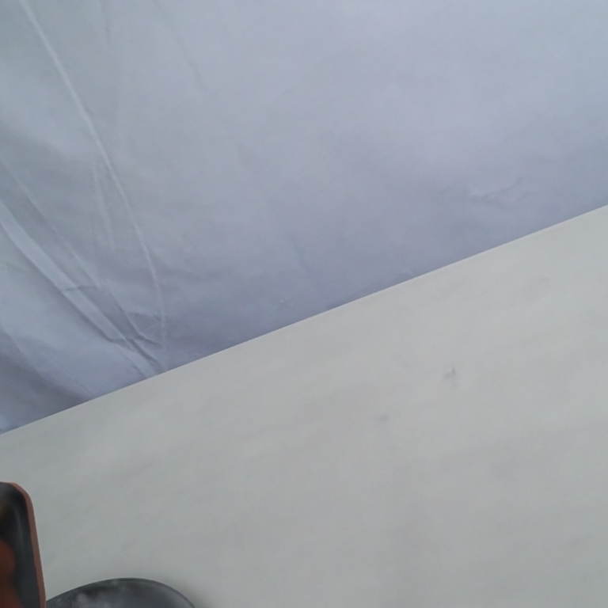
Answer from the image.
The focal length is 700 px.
Query: Tell me the distance from the viewpoint to the spot at (372, 353). Measure in meters.
Result: 0.59 m.
Query: The spot at (123, 567) to the spot at (298, 438), how far? Measure in meters.
Result: 0.15 m.
Query: How much further from the camera does the spot at (388, 334) appear to be than the spot at (341, 530)? Measure in meters.
Result: 0.18 m.
Query: How far away does the spot at (123, 567) sit from the point where this was shot? Measure in meters.
Result: 0.50 m.
